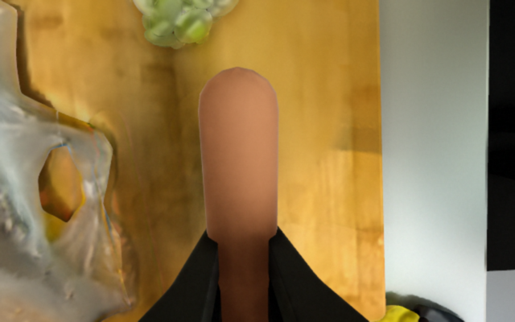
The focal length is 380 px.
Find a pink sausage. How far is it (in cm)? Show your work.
Pixel: (243, 278)
Endpoints: (203, 194), (277, 194)
Size in pixels = 277 - 203 = 74 px
Actual size: about 1.8 cm
Depth = focal length * actual size / size in pixels = 380 * 1.8 / 74 = 9.2 cm
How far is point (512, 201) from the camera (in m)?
0.855
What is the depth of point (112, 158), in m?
0.248
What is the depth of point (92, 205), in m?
0.249
